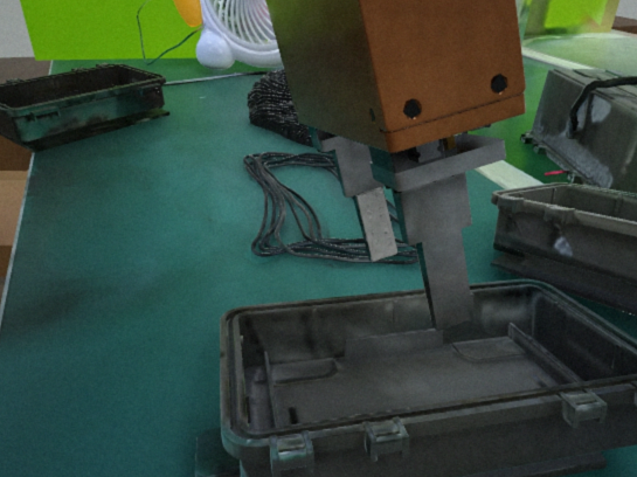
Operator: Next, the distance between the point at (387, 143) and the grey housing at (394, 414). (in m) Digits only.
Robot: 0.092
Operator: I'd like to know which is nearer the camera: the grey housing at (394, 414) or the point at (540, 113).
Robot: grey housing at (394, 414)
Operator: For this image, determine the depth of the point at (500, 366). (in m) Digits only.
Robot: 0.249
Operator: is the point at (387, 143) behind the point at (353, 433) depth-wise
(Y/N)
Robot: N
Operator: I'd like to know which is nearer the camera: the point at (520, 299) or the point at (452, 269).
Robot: point at (452, 269)
